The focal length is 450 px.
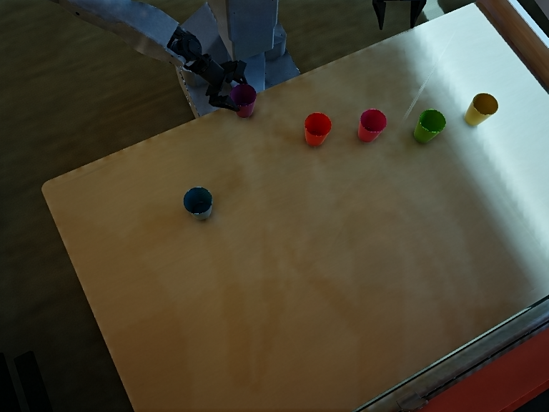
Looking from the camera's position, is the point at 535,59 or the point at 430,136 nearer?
the point at 430,136

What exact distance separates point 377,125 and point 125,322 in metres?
0.90

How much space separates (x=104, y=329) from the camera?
45.78 inches

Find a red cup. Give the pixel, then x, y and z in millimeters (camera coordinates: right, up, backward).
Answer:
[319, 129], at (137, 232, -1360)

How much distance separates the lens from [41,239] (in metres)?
1.99

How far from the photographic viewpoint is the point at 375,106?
1.41 metres

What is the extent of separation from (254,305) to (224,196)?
1.052 feet

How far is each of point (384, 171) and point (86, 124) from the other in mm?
1524

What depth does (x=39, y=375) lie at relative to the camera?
1.78 meters

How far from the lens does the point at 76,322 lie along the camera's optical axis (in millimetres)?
1874

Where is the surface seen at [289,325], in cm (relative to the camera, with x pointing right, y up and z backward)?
(3.9, -31.5, -118.3)

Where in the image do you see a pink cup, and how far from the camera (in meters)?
(372,128), 1.378 meters

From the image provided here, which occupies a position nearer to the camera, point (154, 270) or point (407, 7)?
point (154, 270)

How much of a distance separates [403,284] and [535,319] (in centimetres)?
33.9

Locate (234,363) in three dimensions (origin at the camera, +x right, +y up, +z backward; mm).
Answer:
(-101, -402, -1147)

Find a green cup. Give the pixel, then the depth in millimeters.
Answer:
[427, 128], 1387 millimeters

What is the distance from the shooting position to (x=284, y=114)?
1.39 m

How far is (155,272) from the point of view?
1.22 meters

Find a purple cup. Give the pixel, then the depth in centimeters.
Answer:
[245, 94], 136.1 centimeters

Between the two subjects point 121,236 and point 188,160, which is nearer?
point 121,236

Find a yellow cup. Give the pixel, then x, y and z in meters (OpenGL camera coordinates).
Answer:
(480, 114), at (0.604, 0.270, -1.323)

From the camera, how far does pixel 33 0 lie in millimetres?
2413

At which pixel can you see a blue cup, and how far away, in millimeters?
[193,197], 1245 millimeters
